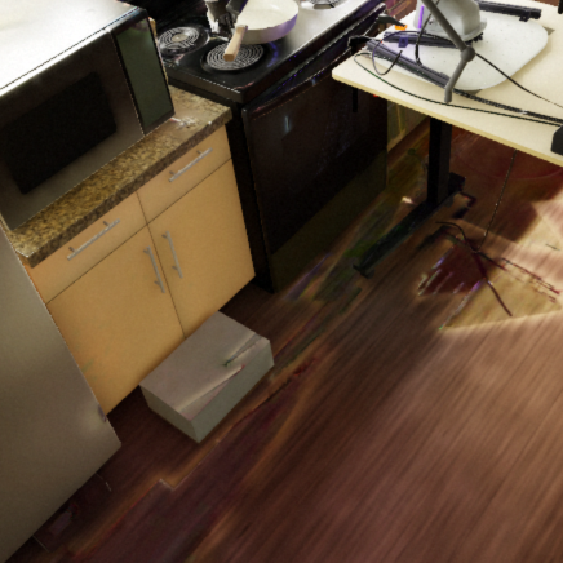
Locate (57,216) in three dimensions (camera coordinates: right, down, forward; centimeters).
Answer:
(-59.4, -17.3, 189.0)

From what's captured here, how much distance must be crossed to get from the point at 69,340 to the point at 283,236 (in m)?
0.86

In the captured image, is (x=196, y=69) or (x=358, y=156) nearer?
(x=196, y=69)

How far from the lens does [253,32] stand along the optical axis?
214.2 cm

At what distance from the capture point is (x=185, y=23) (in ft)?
8.01

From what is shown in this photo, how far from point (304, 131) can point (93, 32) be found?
31.57 inches

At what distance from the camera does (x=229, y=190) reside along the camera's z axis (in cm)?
237.6

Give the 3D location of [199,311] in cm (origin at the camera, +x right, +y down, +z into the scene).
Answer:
(-29.0, 10.7, 252.5)

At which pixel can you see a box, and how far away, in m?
[214,382], 2.323 m

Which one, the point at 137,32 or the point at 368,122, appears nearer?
the point at 137,32

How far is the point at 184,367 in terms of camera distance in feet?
7.81

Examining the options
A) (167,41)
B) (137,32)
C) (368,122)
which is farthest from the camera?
(368,122)

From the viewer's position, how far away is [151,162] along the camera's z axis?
6.595 feet

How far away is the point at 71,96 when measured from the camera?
5.986ft

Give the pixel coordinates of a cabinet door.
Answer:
(191, 229)

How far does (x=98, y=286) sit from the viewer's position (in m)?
2.08

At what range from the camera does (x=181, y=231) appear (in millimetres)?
2270

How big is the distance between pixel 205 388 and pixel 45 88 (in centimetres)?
104.7

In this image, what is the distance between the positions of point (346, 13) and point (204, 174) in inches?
28.40
